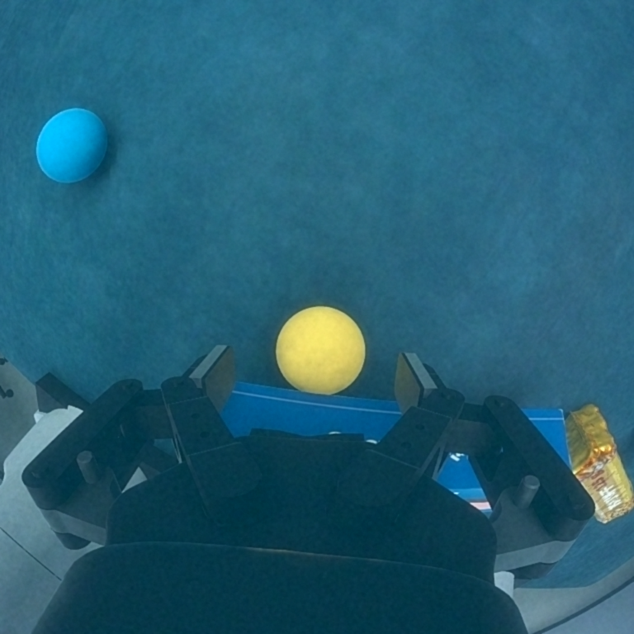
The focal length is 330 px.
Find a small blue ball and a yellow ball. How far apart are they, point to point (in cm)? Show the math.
Small blue ball: at (78, 155), depth ≈ 14.0 cm
Yellow ball: at (336, 356), depth ≈ 15.8 cm
Offset across the image ≈ 18.9 cm
Depth offset = 15.8 − 14.0 = 1.8 cm
Total distance = √(offset across the image² + depth offset²) = √(18.9² + 1.8²) = 19.0 cm
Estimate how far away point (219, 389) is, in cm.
12.7
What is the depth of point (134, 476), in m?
0.244
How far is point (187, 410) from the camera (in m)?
0.080
